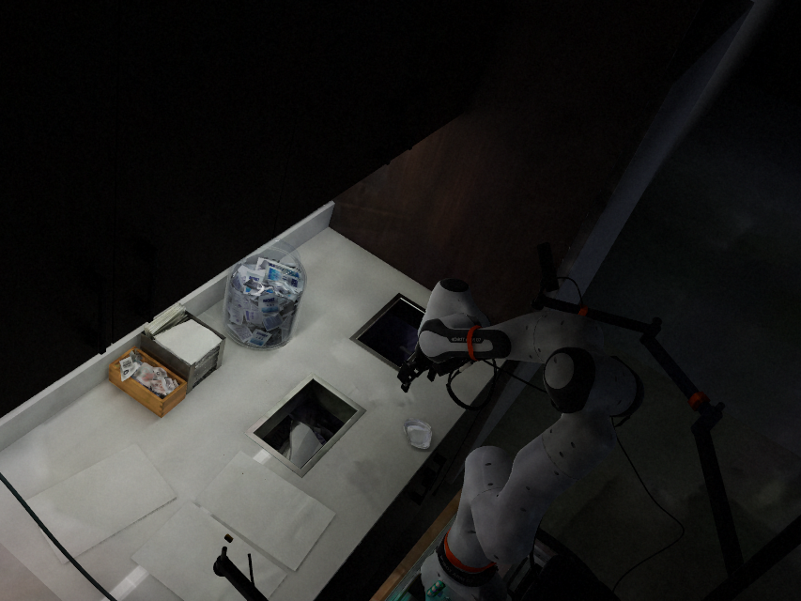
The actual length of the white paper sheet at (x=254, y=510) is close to 0.3 m.
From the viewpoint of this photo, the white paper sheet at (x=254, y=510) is 1.8 m away.
